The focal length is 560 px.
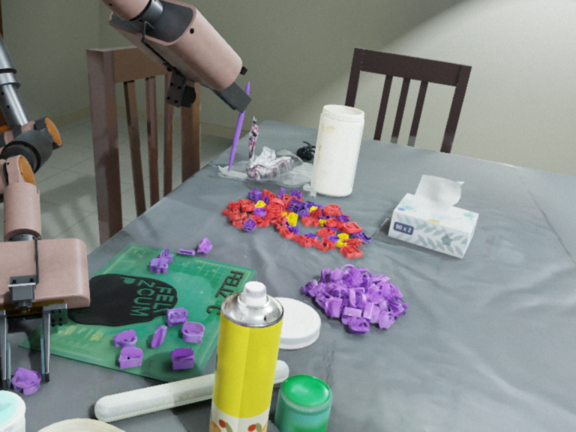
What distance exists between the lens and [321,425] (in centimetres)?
59.6

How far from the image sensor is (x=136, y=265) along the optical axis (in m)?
0.880

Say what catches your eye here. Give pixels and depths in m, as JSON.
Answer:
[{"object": "tissue box", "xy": [453, 226], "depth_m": 1.061}, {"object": "black sheet", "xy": [113, 298], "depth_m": 0.785}, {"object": "tall white canister", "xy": [331, 157], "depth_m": 1.243}, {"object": "yellow spray can", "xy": [246, 367], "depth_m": 0.503}, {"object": "green cap", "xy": [301, 404], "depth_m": 0.584}]

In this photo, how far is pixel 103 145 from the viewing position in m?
1.209

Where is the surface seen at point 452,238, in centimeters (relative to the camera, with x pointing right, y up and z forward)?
(31.2, -4.3, 106.1)

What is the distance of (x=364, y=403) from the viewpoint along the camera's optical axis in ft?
2.170

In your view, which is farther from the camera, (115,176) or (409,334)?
(115,176)

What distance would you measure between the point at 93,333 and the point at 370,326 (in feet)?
1.249

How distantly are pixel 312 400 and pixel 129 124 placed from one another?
905 millimetres

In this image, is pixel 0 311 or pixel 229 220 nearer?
pixel 0 311

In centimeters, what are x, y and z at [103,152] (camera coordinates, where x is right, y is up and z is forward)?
(-40.0, 13.8, 121.5)

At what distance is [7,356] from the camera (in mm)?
604

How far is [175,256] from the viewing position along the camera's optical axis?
92.5 centimetres

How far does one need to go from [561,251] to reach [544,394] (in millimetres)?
526

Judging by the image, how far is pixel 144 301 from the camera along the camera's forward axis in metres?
0.788

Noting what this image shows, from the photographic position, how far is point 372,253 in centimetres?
103.6

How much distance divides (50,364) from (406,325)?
484 mm

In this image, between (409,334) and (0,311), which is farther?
(409,334)
